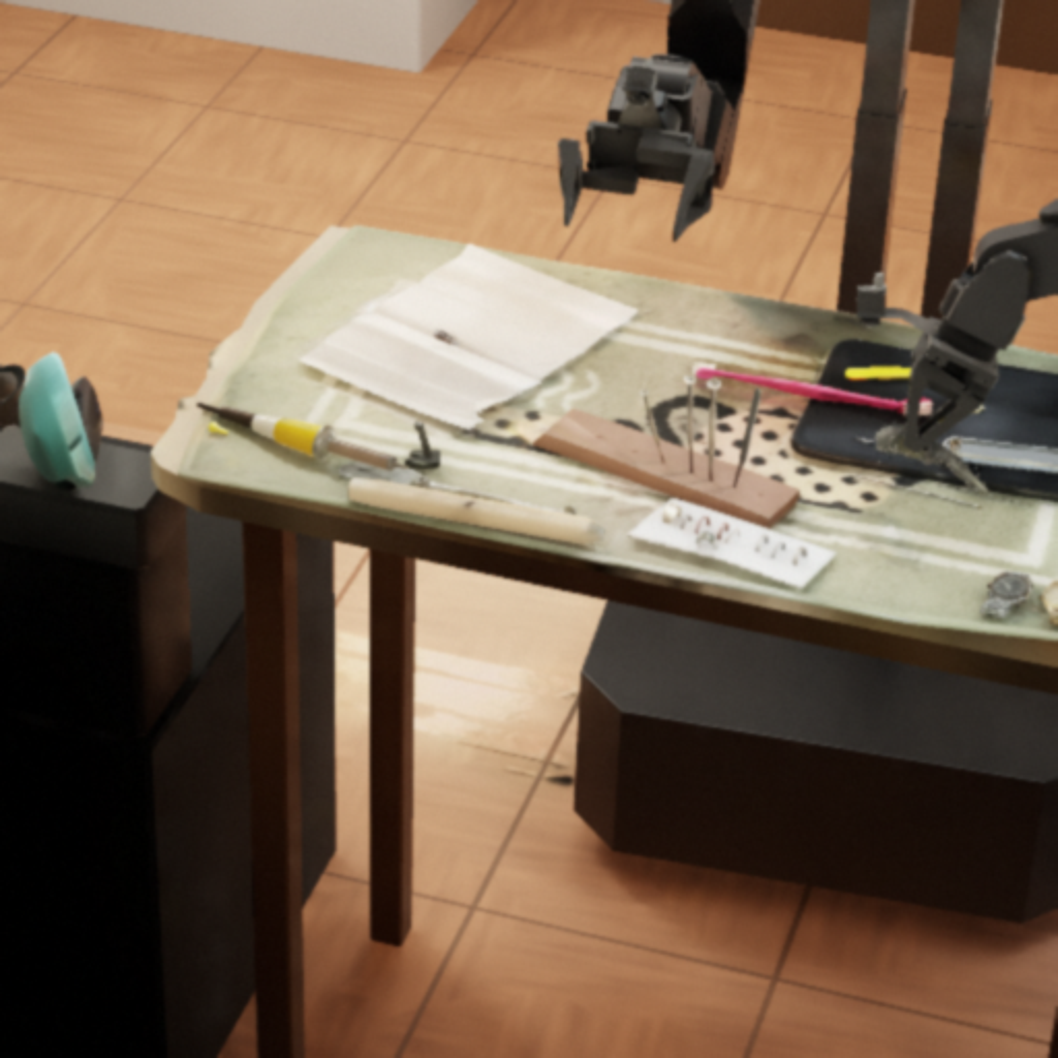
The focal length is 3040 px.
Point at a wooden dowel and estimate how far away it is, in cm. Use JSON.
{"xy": [488, 511], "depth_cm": 266.4}
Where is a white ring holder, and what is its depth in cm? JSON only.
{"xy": [685, 542], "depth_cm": 265.4}
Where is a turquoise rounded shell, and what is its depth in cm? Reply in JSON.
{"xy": [40, 403], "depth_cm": 277.2}
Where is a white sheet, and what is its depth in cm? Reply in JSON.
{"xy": [424, 375], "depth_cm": 288.7}
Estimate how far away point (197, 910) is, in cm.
317.7
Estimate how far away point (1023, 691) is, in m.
3.52
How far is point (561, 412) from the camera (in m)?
2.85
